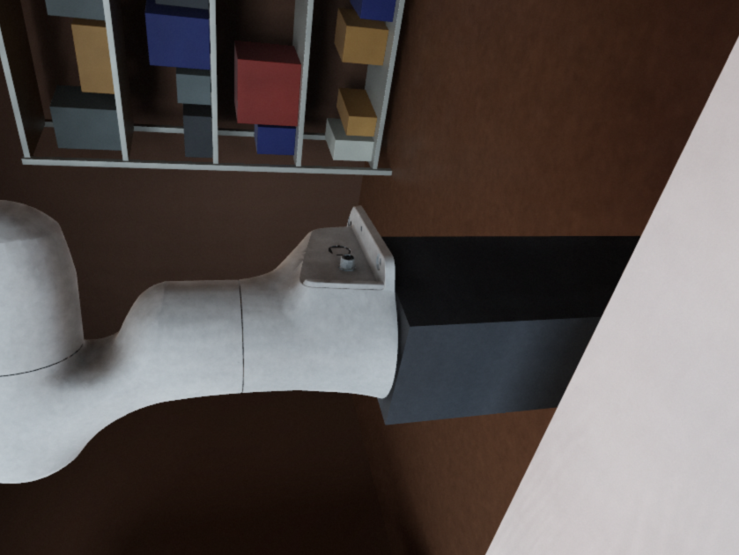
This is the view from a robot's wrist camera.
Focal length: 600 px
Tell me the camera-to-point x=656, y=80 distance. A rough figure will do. about 1.4 metres
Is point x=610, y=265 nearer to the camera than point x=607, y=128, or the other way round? point x=610, y=265
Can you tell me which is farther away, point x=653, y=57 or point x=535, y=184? point x=535, y=184
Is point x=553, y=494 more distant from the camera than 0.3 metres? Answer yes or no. yes
